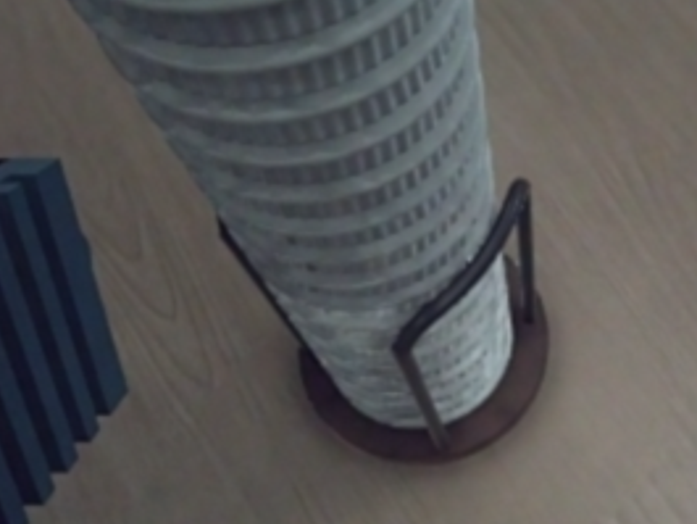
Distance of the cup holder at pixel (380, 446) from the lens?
348 millimetres

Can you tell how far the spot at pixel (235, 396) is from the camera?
385 millimetres

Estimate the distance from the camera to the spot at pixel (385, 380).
296 millimetres

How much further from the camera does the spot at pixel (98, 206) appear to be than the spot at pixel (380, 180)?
257 millimetres

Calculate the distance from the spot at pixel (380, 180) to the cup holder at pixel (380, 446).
182 millimetres

